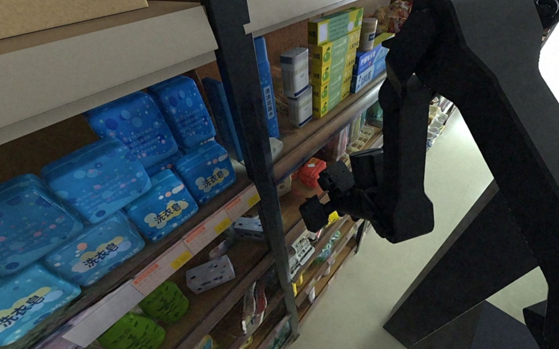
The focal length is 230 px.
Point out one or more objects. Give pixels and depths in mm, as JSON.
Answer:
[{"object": "yellow green toothpaste box", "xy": [322, 93], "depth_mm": 513}, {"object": "blue laundry soap bar", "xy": [77, 264], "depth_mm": 288}]

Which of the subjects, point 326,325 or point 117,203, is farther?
point 326,325

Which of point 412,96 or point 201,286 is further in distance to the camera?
point 201,286

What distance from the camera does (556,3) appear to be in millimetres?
315

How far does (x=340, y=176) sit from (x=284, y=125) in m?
0.19

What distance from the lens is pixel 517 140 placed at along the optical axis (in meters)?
0.15

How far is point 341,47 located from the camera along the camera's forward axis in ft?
1.59

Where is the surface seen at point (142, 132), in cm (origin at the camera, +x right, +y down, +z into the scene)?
(-19.6, -6.2, 31.8)

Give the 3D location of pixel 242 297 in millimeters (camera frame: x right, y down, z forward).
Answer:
(-122, 396, 767)

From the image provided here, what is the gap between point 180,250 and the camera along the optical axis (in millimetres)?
359

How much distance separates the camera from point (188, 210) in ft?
1.21

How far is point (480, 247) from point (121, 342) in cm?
82.5

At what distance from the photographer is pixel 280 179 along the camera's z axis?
468mm

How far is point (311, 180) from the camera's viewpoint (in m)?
0.73

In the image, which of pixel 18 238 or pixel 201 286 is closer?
pixel 18 238

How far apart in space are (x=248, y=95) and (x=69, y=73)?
0.618 ft

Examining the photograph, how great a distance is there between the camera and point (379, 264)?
1.62 meters

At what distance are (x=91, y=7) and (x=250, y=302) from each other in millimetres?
774
